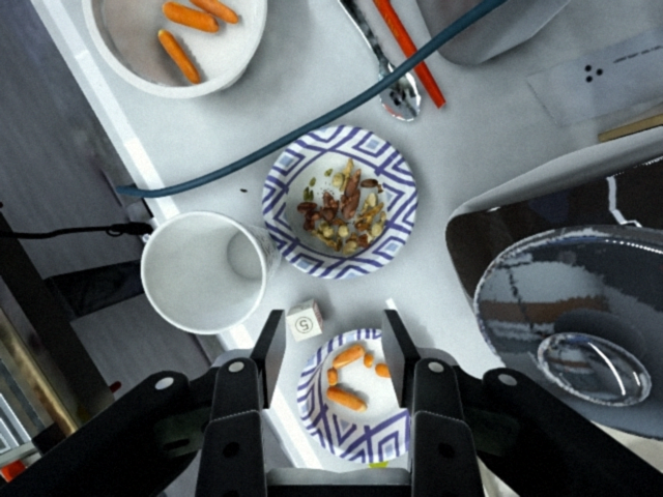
### Judging from the image, how far is the teal power cable at 370,93 from the paper cup at 222,267? (Unit: cm) Answer in JSON.
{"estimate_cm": 22.2}

### depth from camera for the small white cube at 308,315
(Unit: cm) Answer in JSON.
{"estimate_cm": 27.0}

### Next: the paper cup at 222,267 or the teal power cable at 370,93, which is closer to the camera? Answer in JSON.
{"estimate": "teal power cable"}

### Distance to pixel 298,212 exceeds distance to pixel 614,489 by how much? (Unit: cm) Answer in JSON.
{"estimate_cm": 24.0}

### Tell me if the patterned paper bowl at 327,156 is nearer to the camera than 10 cm. Answer in JSON.
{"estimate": false}

